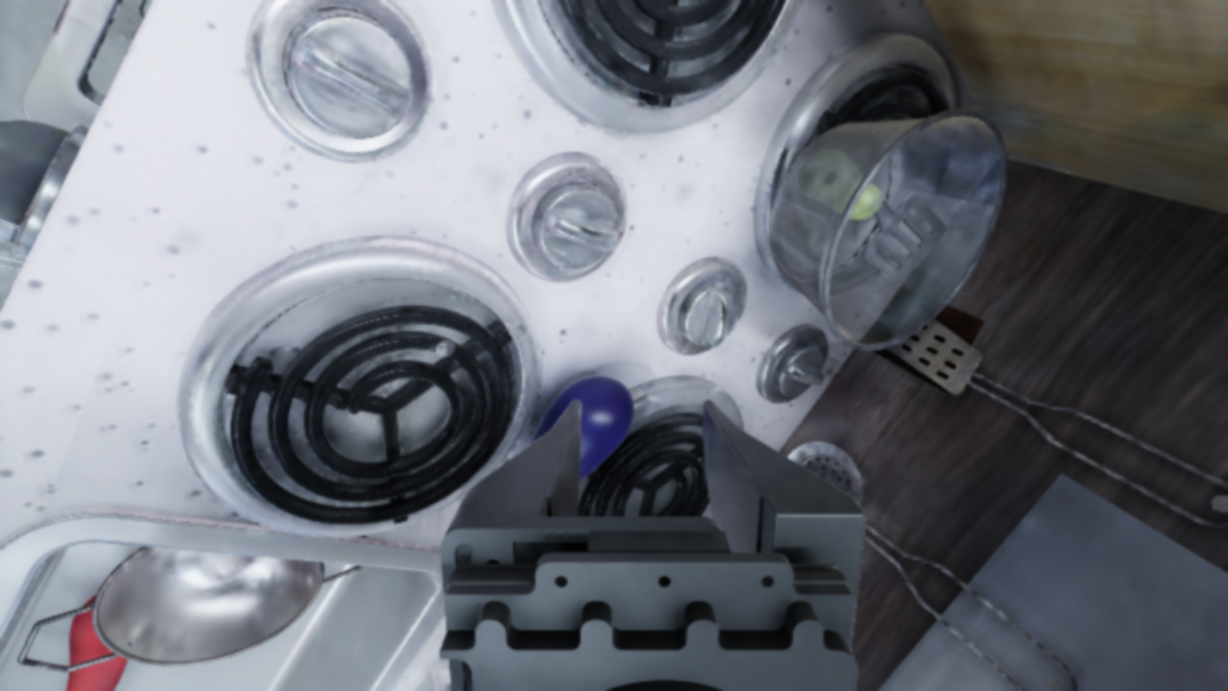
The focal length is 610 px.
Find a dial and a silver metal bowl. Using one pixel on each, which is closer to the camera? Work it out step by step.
Dial: pixel (349, 79), depth: about 17.1 cm
Silver metal bowl: pixel (144, 621), depth: about 30.0 cm
Depths: 17.1 < 30.0
Closer: dial
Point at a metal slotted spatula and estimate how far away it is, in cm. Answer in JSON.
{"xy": [964, 375], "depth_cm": 33.8}
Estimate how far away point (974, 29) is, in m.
0.29
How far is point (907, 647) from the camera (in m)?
0.33
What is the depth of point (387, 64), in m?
0.18
